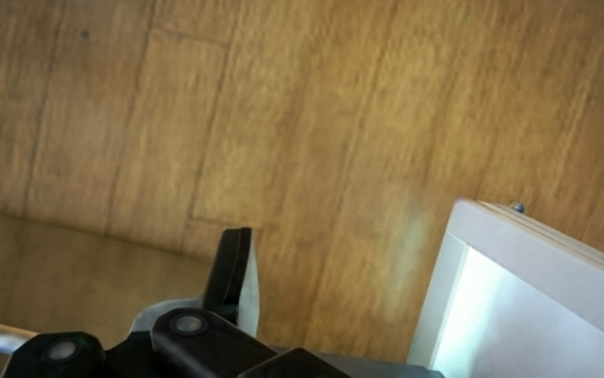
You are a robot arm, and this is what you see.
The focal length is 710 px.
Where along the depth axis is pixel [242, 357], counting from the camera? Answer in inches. 4.1
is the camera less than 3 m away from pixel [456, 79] yep
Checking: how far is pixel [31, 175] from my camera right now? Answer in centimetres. 118.8
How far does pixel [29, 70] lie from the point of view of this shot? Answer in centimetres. 114.9
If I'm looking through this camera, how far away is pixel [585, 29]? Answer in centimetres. 140.1
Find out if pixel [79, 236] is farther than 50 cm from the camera yep
